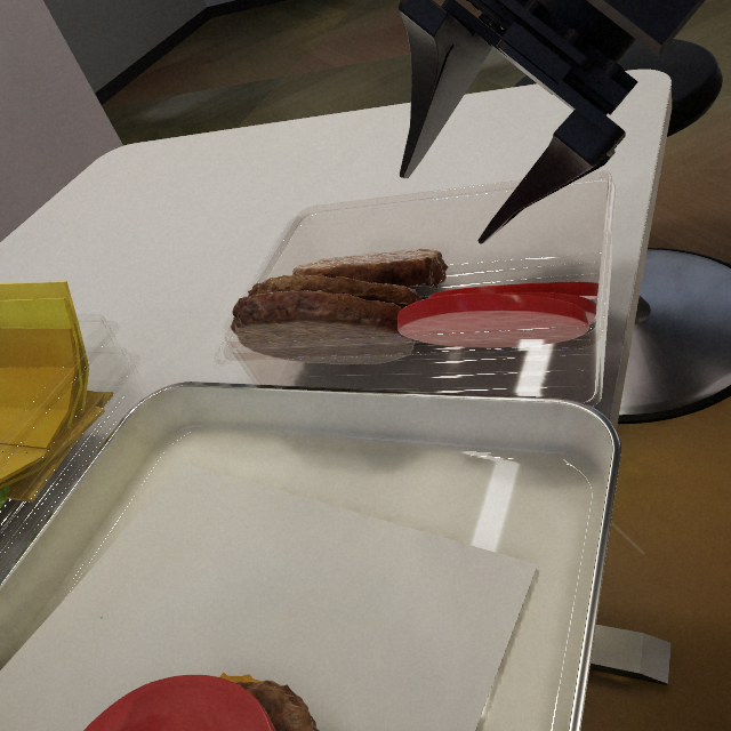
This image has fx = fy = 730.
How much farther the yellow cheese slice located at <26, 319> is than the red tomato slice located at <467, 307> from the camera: 4 inches.
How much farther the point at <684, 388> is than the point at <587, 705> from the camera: 14 inches.
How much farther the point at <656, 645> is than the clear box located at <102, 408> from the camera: 27 inches.
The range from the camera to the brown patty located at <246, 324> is 14 inches.
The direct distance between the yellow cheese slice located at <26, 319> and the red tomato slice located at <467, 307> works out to 10 inches.
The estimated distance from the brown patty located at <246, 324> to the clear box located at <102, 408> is 4 inches.
